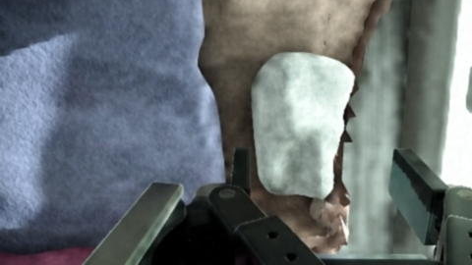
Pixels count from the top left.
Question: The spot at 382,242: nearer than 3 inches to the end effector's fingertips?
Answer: no

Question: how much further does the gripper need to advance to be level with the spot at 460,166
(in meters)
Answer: 0.023 meters

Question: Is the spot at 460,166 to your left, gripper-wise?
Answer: no

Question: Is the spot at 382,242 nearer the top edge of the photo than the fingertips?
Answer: no

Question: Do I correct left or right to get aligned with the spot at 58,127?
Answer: left

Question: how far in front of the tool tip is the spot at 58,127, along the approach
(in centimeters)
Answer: 3.3 centimeters

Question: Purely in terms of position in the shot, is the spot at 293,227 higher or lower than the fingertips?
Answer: lower

